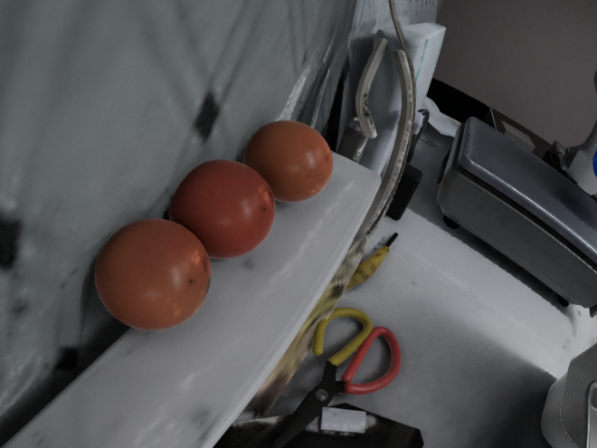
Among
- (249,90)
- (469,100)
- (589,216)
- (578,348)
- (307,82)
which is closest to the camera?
(249,90)

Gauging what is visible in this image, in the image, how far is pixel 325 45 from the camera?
24.9 cm

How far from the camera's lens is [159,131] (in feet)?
0.419

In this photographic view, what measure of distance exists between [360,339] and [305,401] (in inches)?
3.51

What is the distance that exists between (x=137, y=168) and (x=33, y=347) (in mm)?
96

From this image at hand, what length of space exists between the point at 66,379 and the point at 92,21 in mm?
179

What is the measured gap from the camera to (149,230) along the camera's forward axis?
129 mm

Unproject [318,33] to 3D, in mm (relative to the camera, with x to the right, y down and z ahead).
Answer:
(21, -144, 226)

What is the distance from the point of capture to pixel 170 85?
0.119 metres

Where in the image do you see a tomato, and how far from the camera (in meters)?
(238, 209), 0.155 meters

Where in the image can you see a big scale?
(571,269)

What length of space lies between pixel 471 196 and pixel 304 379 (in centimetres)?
32.2

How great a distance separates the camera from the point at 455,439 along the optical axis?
25.6 centimetres

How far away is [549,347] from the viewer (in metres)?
0.360

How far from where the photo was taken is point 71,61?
2.88 inches

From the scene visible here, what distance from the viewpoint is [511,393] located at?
0.302m

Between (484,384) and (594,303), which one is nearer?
(484,384)

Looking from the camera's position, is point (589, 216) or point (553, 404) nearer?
point (553, 404)

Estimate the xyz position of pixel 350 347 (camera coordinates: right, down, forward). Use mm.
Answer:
(49, 108, 281)
